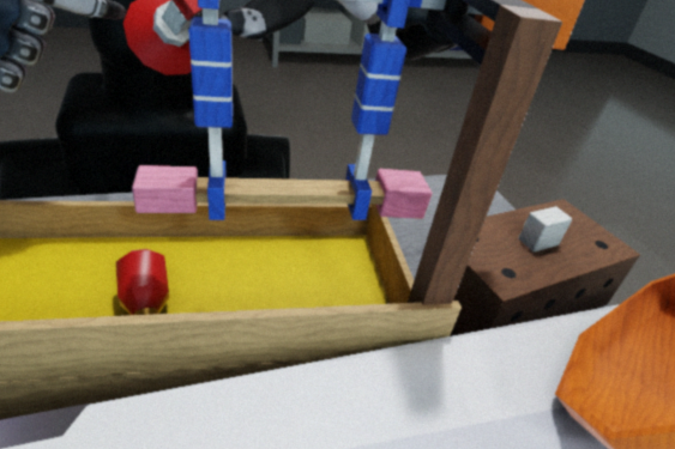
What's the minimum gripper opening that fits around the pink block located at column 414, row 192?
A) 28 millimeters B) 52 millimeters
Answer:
A
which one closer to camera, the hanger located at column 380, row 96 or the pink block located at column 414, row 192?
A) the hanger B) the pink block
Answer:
A
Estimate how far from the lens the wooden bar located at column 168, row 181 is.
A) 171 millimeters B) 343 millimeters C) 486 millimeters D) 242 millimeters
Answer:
D
